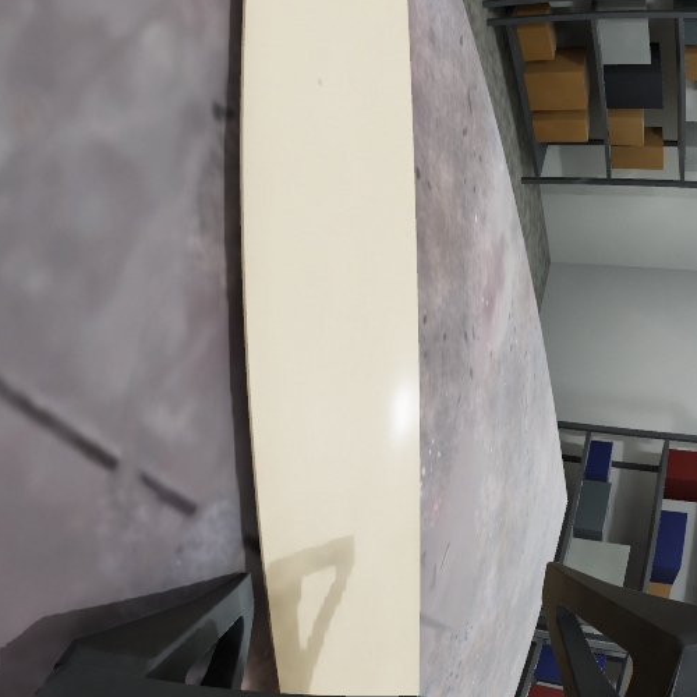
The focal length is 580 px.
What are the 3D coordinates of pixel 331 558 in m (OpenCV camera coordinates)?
(-0.007, 0.077, 0.205)

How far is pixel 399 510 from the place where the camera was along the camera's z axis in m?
0.251

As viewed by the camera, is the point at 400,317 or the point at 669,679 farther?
the point at 400,317

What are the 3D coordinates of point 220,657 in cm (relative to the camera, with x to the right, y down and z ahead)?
(-3.6, 8.6, 14.4)

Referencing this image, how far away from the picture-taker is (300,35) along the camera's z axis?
0.516ft

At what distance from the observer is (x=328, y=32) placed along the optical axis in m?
0.170

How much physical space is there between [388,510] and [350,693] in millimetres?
88

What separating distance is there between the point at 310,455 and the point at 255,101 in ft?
0.358

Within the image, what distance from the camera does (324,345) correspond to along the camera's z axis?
0.188 meters

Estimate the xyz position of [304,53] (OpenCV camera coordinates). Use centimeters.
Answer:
(-1.4, -8.9, 16.0)

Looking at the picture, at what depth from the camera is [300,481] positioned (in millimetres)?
182

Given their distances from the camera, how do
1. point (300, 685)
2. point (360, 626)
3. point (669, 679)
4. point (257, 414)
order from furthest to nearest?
point (360, 626) → point (300, 685) → point (257, 414) → point (669, 679)

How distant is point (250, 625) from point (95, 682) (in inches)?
3.15

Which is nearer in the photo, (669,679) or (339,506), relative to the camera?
(669,679)

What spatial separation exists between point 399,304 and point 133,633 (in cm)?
16.1

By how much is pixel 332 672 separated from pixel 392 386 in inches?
4.79

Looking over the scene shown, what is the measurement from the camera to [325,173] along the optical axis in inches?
7.02

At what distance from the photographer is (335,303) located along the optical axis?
7.54 inches

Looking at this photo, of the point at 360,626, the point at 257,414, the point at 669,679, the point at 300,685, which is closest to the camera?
the point at 669,679

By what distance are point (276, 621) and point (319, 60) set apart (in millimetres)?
177

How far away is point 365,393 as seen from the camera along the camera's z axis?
0.217 m

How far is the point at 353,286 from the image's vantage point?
20.1 cm
